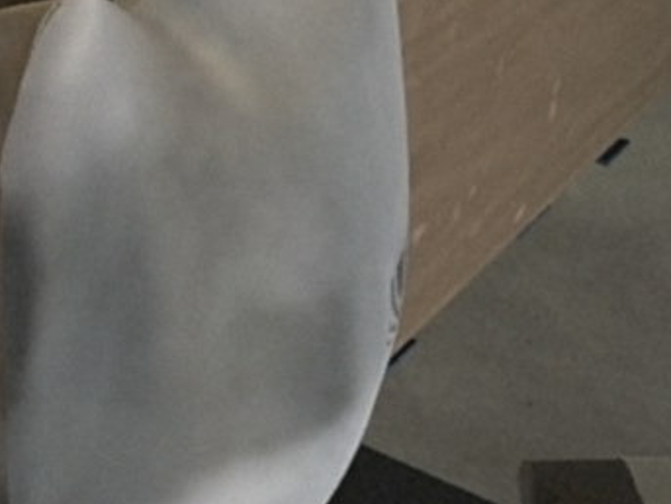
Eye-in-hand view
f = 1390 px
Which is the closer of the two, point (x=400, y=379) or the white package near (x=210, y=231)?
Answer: white package near (x=210, y=231)
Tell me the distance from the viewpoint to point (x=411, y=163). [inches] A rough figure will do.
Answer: 14
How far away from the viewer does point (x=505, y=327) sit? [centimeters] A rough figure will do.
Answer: 117
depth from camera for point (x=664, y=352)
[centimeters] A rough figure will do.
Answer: 110
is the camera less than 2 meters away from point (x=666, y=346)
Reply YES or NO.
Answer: YES
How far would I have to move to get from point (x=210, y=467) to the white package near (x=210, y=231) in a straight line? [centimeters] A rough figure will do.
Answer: 3
